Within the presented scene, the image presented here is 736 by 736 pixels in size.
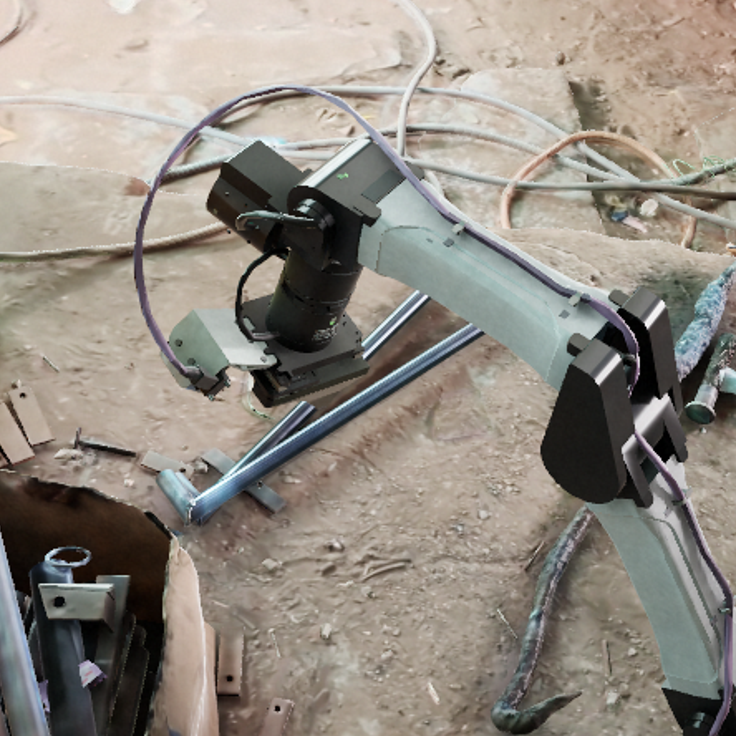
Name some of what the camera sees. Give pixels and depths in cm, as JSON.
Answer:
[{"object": "t-shaped metal rod", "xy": [715, 370], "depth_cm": 144.8}]

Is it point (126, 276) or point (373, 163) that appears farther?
point (126, 276)

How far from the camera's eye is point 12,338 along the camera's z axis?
1.48 m

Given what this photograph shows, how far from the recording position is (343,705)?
48.24 inches

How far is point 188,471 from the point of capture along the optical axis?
1369 mm

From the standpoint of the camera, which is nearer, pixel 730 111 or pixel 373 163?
pixel 373 163

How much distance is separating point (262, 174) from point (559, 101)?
105.8 centimetres

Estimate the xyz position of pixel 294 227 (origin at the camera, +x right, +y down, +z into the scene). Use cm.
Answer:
(-5.2, -9.9, 101.3)

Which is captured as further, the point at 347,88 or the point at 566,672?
the point at 347,88

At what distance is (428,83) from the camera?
2.12 m

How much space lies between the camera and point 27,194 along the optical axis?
1625 millimetres

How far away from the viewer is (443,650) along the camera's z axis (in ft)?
4.14

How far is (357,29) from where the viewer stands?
7.410 ft

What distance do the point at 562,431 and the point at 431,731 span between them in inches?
14.54

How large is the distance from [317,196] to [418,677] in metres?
0.47

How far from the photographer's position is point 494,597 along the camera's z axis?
1299mm

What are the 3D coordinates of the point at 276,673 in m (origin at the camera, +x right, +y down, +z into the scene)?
(-0.079, 0.263, 1.243)

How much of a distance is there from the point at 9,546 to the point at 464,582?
40.4 cm
